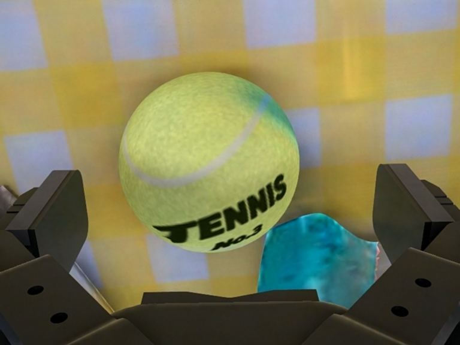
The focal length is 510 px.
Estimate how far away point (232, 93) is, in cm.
16.5
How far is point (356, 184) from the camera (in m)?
0.23
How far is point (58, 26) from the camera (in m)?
0.20
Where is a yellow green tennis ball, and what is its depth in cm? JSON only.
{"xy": [205, 195], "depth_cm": 15.7}
